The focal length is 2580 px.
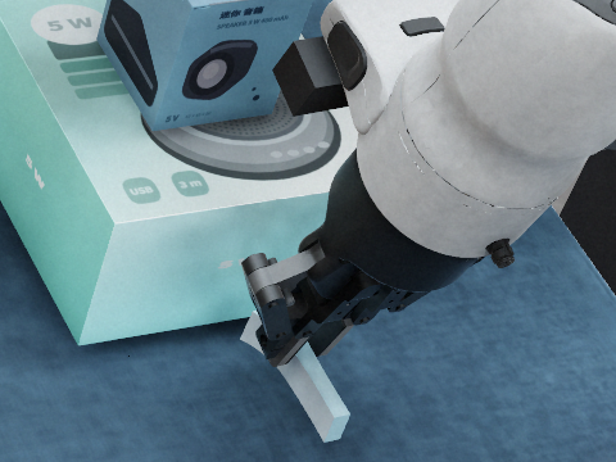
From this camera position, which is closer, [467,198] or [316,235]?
[467,198]

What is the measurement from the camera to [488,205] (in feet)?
3.596

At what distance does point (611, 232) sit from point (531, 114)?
638 millimetres

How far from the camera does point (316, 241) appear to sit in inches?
46.64

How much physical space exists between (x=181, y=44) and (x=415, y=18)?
14.5 centimetres

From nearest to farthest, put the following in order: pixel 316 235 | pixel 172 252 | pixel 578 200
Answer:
pixel 316 235, pixel 172 252, pixel 578 200

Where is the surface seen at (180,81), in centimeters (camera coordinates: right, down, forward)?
(-6.3, -7.3, 127.0)

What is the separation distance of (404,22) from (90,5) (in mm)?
252

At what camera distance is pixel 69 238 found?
1.287 metres

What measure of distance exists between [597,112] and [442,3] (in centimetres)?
15.2

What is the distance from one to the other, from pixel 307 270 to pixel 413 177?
10.3 centimetres

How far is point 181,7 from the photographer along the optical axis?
1.241m

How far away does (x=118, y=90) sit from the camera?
130.3 cm

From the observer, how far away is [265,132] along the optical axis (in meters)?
1.313

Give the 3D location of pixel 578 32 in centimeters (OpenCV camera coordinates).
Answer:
(10.5, -7.7, 100.8)

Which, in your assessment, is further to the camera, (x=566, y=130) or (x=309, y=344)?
(x=309, y=344)

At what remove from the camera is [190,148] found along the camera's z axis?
50.74 inches

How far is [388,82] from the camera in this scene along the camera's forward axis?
1.118 m

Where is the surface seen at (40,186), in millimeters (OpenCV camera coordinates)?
(-135, -22, 1308)

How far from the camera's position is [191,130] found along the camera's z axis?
1.299m

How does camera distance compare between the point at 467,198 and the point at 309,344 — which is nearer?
the point at 467,198

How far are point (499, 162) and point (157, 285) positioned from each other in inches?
10.67

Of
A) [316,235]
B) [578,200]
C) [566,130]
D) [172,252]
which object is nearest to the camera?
[566,130]
